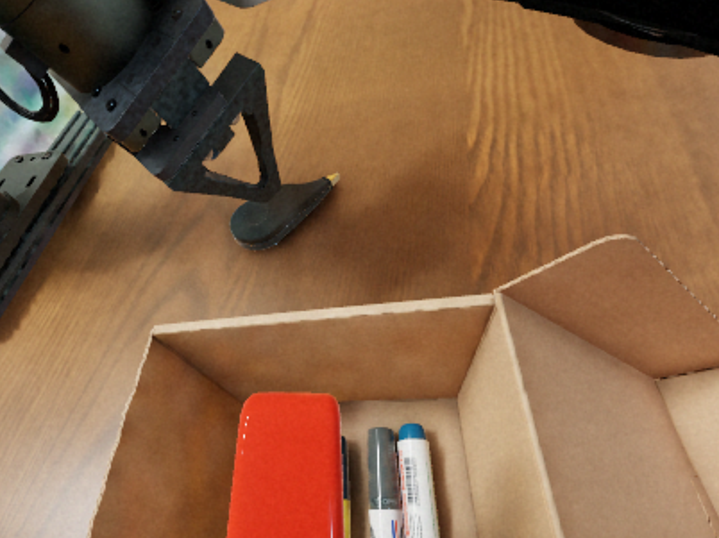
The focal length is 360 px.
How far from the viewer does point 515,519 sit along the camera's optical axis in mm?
114

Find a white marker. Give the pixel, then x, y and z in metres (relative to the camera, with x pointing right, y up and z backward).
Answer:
(417,529), at (0.024, -0.120, -0.153)

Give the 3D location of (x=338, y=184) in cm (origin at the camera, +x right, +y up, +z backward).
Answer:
(-2.5, 6.6, -33.0)

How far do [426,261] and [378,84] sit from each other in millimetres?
234

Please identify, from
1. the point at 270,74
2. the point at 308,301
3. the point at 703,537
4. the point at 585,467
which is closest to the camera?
the point at 585,467

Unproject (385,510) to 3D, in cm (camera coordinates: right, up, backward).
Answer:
(1.0, -11.6, -15.8)

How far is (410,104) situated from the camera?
387 mm

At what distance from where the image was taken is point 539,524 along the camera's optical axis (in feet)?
0.317

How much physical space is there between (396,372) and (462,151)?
225mm

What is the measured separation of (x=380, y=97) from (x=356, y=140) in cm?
6.6

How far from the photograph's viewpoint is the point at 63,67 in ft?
0.501

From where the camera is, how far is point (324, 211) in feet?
1.024

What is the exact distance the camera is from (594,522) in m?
0.100

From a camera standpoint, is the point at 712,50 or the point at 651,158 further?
the point at 651,158

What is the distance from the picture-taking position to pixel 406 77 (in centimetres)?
41.6

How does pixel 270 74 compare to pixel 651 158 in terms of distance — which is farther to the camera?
pixel 270 74

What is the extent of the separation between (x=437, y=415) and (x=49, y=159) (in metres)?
0.430

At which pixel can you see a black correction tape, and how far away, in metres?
(283, 213), 0.294 metres

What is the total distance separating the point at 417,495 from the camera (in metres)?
0.161
